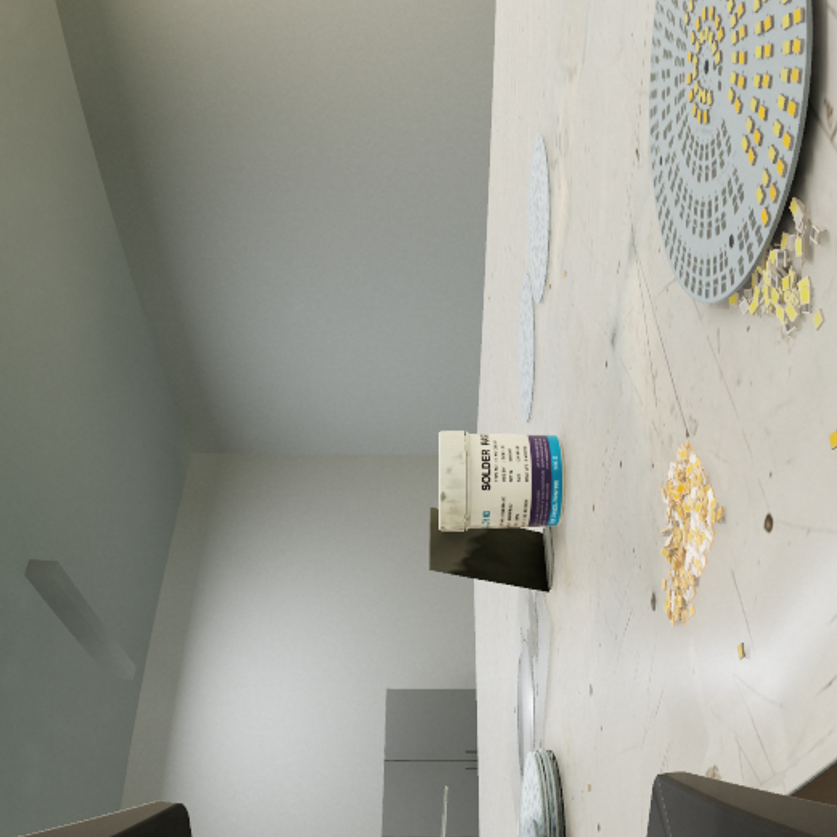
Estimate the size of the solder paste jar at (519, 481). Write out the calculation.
Actual size ≈ 5.9 cm
Endpoints: (465, 481), (565, 481)
Size in the image = 565 − 465 = 100 px
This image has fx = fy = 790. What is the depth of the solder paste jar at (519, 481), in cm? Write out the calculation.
Distance = focal length × actual size / size in the image = 790 × 5.9 / 100 = 46.6 cm
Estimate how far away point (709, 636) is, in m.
0.21
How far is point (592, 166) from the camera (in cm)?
37.3
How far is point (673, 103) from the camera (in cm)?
22.2
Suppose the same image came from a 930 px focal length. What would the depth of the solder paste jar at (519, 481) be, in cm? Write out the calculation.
Distance = focal length × actual size / size in the image = 930 × 5.9 / 100 = 54.9 cm
